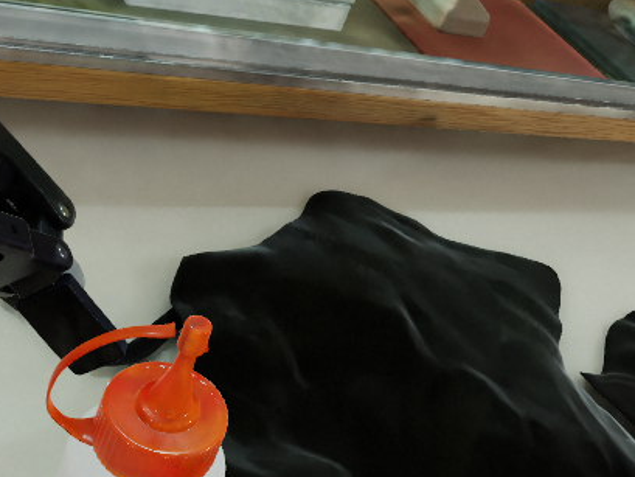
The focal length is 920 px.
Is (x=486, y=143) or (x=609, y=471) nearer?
(x=609, y=471)

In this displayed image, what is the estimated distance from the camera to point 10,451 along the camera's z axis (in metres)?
0.48

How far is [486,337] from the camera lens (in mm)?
638

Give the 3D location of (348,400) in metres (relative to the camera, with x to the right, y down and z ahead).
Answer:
(0.018, 0.094, 0.534)

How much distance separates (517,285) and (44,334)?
1.565ft

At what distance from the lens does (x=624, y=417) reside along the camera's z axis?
674mm

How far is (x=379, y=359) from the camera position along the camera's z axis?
1.857ft

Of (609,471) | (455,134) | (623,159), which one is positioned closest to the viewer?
(609,471)

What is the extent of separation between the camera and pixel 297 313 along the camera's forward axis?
0.58 metres

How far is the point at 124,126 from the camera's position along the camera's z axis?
29.36 inches

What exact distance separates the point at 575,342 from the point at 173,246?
1.076 feet

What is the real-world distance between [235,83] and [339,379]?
8.86 inches

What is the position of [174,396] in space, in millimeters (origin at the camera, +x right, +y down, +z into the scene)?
(-44, 49, 288)

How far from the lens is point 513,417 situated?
54.5 centimetres

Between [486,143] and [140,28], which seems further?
[486,143]

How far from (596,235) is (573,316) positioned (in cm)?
16.0

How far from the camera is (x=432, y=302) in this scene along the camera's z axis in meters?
0.65

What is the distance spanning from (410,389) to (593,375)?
0.664 ft

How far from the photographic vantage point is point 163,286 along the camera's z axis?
2.008 ft

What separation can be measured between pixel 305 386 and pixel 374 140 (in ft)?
1.26

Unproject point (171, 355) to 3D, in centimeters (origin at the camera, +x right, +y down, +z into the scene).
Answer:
(-8.8, 7.1, 56.6)

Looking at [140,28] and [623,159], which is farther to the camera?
[623,159]

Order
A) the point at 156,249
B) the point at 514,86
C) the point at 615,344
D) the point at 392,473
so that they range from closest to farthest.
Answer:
1. the point at 392,473
2. the point at 156,249
3. the point at 615,344
4. the point at 514,86
